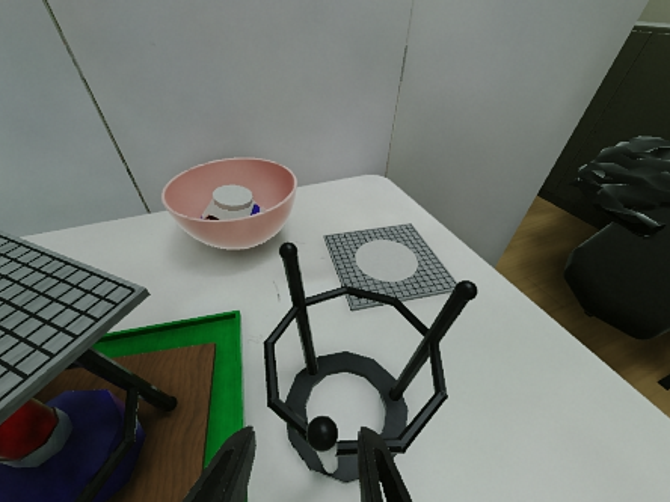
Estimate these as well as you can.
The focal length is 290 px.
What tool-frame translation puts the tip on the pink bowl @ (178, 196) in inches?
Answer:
Left by 6.8in, then up by 3.2in, then forward by 10.6in.
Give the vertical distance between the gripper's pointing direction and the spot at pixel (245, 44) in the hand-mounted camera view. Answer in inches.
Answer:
Up by 10.0in.
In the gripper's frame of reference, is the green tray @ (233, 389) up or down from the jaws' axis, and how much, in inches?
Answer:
Down by 2.6in.
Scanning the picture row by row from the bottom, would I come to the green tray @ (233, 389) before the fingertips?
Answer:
No.
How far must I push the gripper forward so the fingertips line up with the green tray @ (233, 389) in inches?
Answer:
4.4in.
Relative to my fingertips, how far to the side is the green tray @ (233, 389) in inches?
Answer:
Left by 2.7in.
